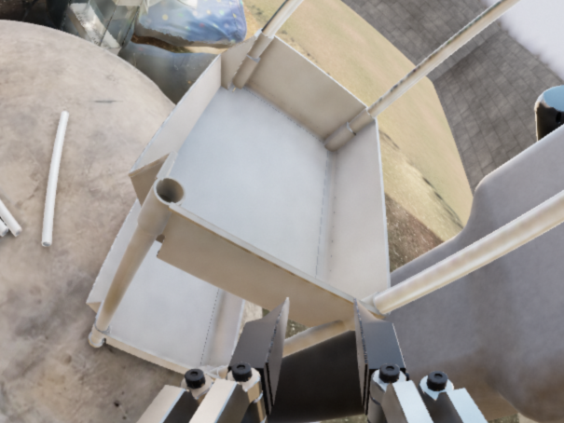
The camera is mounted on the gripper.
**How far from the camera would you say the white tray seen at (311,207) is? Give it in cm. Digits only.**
34.9

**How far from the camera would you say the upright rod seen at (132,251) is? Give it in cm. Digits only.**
20.8

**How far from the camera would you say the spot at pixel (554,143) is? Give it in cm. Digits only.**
27.0

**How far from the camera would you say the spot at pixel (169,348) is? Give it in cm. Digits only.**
42.9

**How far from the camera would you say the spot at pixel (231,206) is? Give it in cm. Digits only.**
28.7

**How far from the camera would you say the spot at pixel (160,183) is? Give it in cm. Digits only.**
17.7

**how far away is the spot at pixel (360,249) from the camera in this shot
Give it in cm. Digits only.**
28.6

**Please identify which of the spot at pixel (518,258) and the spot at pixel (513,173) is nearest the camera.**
spot at pixel (518,258)

